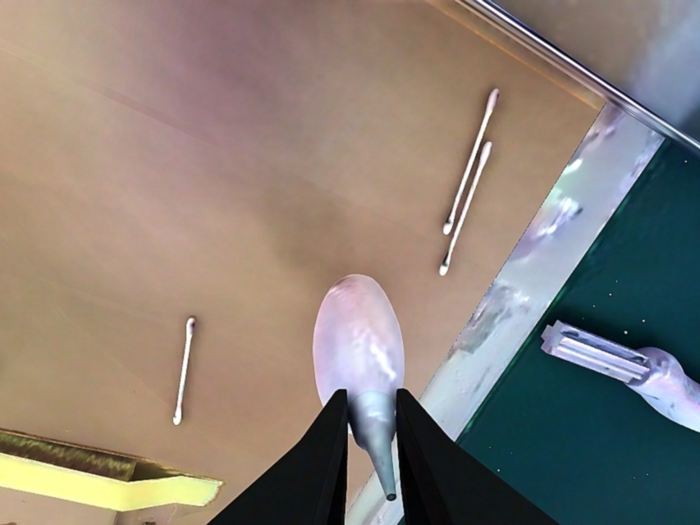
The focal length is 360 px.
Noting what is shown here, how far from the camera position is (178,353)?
0.205 metres

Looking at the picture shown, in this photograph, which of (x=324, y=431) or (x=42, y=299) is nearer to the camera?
(x=324, y=431)

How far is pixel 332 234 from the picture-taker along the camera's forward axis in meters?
0.189

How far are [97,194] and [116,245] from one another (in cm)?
2.5

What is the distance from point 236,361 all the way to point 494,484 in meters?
0.176

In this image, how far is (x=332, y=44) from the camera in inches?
6.29

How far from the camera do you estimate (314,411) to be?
0.227 m

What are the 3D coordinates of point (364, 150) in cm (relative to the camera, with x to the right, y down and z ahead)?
(0.7, -5.4, 17.6)

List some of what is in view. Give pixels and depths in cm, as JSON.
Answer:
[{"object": "white plastic bottle", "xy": [345, 358], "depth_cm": 11.4}, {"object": "cotton swab", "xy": [486, 148], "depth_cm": 17.7}]

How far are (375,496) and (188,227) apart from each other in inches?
8.68

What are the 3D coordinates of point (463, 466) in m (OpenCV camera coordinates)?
(0.020, 0.036, 0.064)

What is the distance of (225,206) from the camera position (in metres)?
0.179

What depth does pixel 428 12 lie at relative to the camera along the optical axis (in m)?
0.159

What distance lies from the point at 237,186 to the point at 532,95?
14.8 cm

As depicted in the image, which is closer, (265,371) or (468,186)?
(468,186)

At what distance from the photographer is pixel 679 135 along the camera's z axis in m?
0.176

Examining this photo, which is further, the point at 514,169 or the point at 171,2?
the point at 514,169

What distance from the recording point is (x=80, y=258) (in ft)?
0.597
